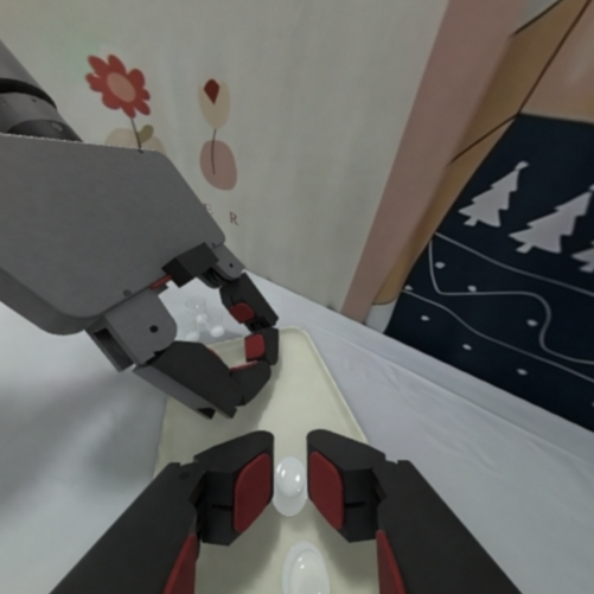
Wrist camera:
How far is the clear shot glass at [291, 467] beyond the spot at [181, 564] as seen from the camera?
2.9 inches
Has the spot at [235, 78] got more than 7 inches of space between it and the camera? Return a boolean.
true
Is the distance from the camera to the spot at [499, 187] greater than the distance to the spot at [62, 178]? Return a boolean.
true
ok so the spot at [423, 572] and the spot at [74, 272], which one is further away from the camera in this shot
the spot at [74, 272]
